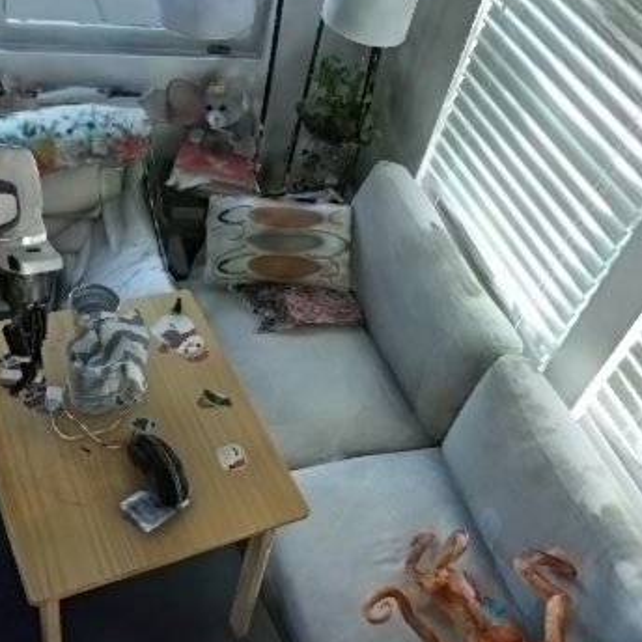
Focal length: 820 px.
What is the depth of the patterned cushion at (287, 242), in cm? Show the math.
Actual span ≈ 45.6 cm
Edges: (205, 240), (348, 244)
Span in pixels = √((348 − 205)² + (244 − 240)²) = 143 px
Distance from the camera = focal length × actual span ÷ span in pixels = 820 × 45.6 ÷ 143 = 261.5 cm
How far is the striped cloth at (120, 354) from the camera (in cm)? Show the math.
Actual span ≈ 13.1 cm
Edges: (73, 352), (147, 356)
Span in pixels = √((147 − 73)² + (356 − 352)²) = 74 px
Distance from the camera = focal length × actual span ÷ span in pixels = 820 × 13.1 ÷ 74 = 145.2 cm
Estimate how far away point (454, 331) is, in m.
2.263
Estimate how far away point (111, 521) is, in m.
1.382
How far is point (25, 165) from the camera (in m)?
1.190
